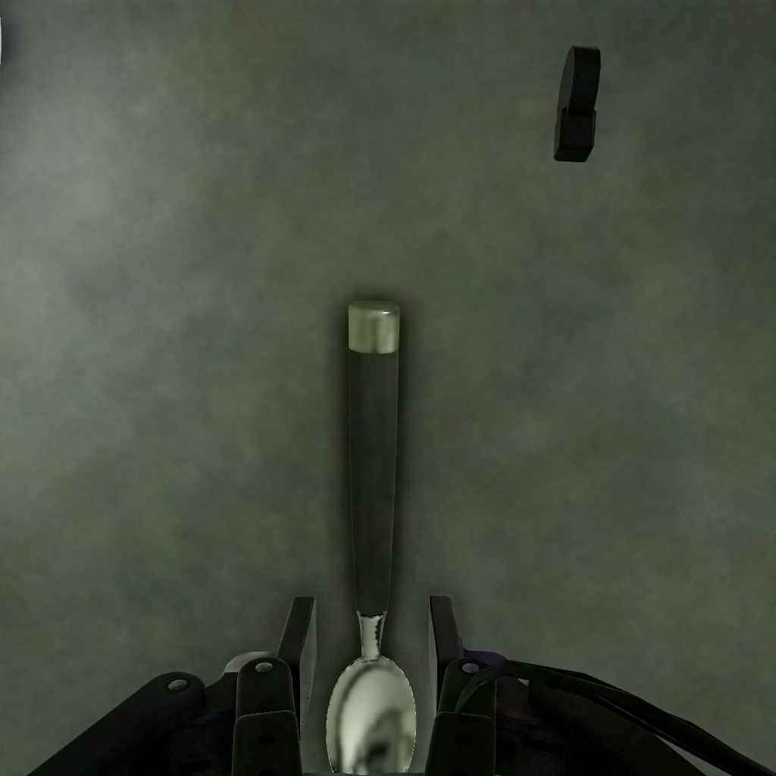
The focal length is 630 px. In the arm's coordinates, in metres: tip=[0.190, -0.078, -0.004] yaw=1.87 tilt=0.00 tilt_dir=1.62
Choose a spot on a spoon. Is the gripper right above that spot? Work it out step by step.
Spoon: at (381, 722)
Spot straight below the gripper: (373, 618)
Error right in the image ~ 0.003 m
Error up in the image ~ -0.042 m
Image right, in the arm's axes = (cos(yaw), sin(yaw)) = (cos(1.87), sin(1.87)) = (-0.295, 0.956)
Image up, in the arm's axes = (-sin(yaw), cos(yaw)) = (-0.956, -0.295)
Move = error right * image right + error up * image up = 0.003 * (-0.295, 0.956) + (-0.042) * (-0.956, -0.295) = (0.039, 0.015) m
Target = tip + move = (0.190, -0.078) + (0.039, 0.015) = (0.229, -0.063) m
Distance to move = sqrt(0.039**2 + 0.015**2) = 0.042 m
Lined up (within 0.02 m)? 0.042 >= 0.02, so no
